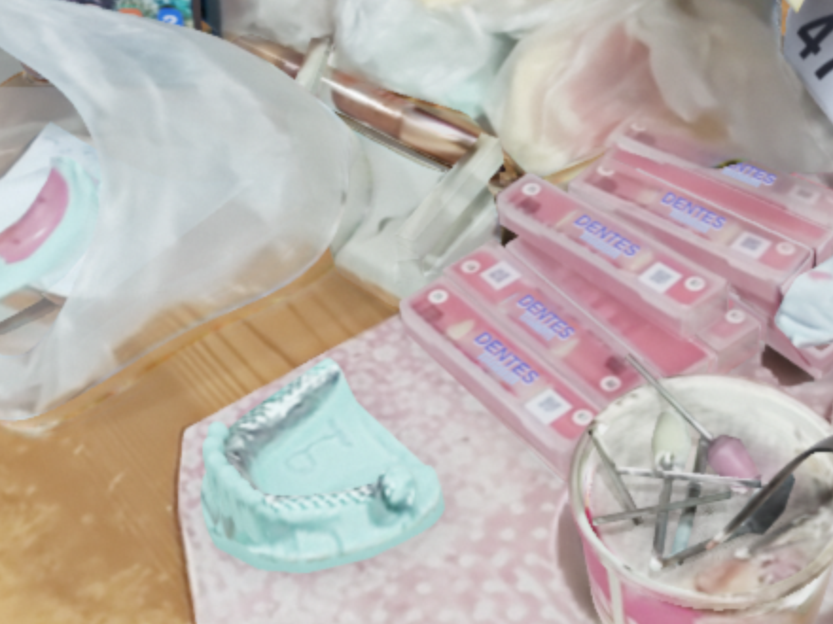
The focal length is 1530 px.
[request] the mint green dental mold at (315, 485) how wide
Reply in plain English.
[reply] I'd say 0.064m.
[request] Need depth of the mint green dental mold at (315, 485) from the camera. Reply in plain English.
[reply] Its depth is about 0.477m.
